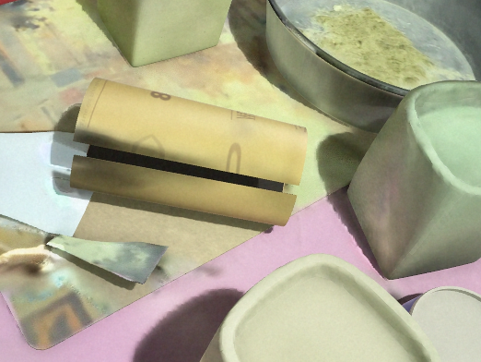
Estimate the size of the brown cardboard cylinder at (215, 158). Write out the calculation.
Real size ≈ 13.5 cm
Opposite edges: (74, 130), (301, 175)
Size in the image = √((301 − 74)² + (175 − 130)²) = 231 px
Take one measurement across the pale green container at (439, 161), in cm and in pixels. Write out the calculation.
Real size ≈ 12.0 cm
Opposite edges: (432, 82), (432, 271)
Size in the image = 271 − 82 = 189 px
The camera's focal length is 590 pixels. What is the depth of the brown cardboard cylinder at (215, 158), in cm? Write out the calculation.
Depth = focal length × real size ÷ size in the image = 590 × 13.5 ÷ 231 = 34.5 cm
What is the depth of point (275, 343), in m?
0.25
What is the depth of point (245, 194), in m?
0.35
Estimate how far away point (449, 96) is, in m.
0.37
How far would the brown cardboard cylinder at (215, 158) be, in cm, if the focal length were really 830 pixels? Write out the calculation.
Depth = focal length × real size ÷ size in the image = 830 × 13.5 ÷ 231 = 48.5 cm
